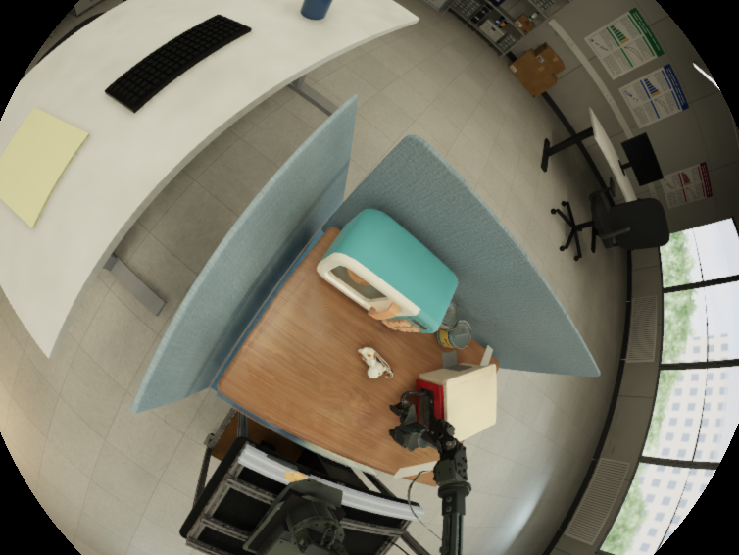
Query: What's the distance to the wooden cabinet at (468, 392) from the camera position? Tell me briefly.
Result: Approximately 50cm.
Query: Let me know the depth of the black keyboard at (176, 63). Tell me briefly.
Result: About 35cm from the camera.
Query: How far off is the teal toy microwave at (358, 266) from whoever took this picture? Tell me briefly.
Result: 38cm, roughly.
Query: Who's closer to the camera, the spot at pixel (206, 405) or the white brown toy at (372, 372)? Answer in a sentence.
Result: The white brown toy at (372, 372) is nearer.
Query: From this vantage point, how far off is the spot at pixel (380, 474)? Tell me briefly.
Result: 116cm or so.
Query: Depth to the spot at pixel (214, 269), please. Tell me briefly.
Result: 31cm.
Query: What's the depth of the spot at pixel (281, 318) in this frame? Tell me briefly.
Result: Estimated at 47cm.
